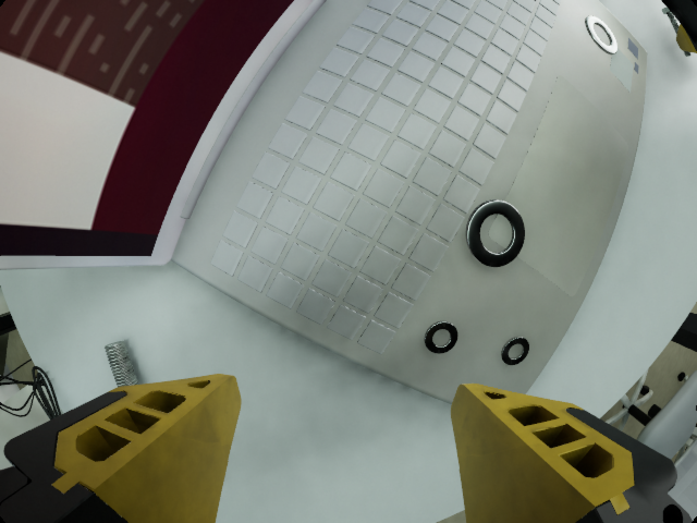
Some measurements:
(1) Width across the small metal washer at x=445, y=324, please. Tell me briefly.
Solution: 0.8 inches wide.
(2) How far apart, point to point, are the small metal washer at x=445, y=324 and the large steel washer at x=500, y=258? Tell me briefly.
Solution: Roughly 1.8 inches.
